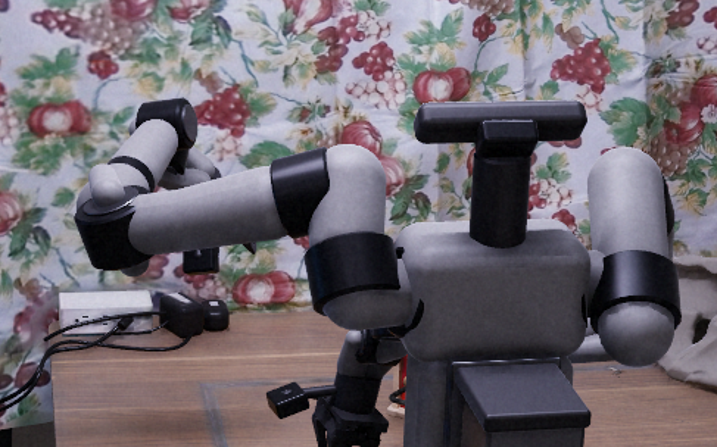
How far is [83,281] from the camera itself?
3.057 metres

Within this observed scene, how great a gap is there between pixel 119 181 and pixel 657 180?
23.10 inches

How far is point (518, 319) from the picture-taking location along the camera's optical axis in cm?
206.2

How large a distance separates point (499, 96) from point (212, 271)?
781 mm

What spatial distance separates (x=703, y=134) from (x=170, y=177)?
108.4 cm

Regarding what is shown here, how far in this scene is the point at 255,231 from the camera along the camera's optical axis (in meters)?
2.081

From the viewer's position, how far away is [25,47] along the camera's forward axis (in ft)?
9.493

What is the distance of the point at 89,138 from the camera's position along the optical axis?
2.968m

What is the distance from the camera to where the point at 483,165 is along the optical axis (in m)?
2.024

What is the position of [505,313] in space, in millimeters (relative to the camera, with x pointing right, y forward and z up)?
(154, 2056, -94)

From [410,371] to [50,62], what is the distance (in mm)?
1024

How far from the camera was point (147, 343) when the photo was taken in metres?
2.979

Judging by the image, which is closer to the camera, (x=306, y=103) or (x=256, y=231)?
(x=256, y=231)

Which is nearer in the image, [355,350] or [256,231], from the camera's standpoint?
[256,231]

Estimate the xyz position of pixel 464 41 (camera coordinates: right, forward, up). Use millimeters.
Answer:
(162, 3003, 277)

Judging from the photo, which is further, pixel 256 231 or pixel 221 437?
pixel 221 437

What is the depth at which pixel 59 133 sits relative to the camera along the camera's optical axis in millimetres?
2956
